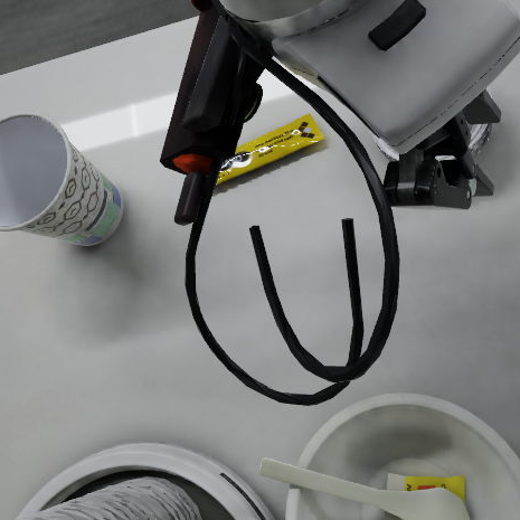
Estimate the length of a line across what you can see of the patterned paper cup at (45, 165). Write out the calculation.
True size ~ 8.4 cm
Opposite edges: (34, 233), (54, 120)
Size in the image = sqrt((54 - 34)**2 + (233 - 120)**2) = 115 px
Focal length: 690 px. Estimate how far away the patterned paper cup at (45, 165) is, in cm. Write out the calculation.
Distance from the camera = focal length * true size / size in the image = 690 * 8.4 / 115 = 50.4 cm
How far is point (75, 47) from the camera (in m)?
1.740
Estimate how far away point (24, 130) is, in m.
0.526
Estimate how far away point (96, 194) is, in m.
0.537
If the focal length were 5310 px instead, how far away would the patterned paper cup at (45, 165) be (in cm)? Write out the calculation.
Distance from the camera = focal length * true size / size in the image = 5310 * 8.4 / 115 = 387.9 cm
